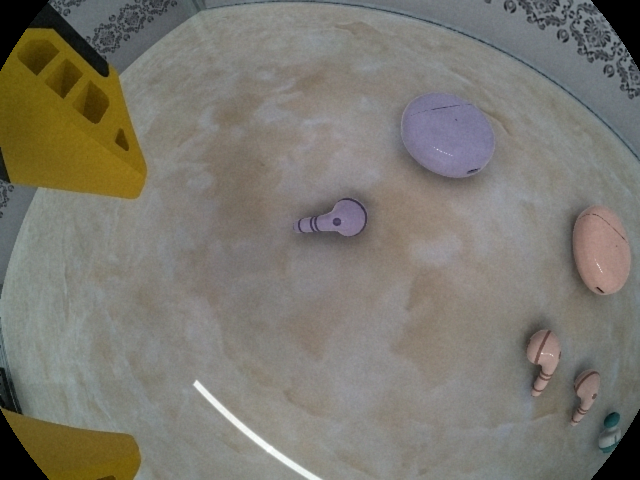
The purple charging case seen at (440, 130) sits 9.7 cm from the camera.
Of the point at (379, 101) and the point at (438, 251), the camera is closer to the point at (438, 251).
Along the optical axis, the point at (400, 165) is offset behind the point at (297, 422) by 3.0 cm.
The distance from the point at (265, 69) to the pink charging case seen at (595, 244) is 24.7 cm.
